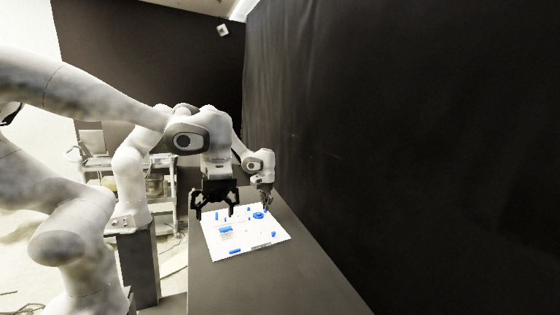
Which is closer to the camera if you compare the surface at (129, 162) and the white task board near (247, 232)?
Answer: surface at (129, 162)
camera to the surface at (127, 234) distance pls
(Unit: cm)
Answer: 99.9
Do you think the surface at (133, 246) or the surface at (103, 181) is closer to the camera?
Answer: surface at (133, 246)
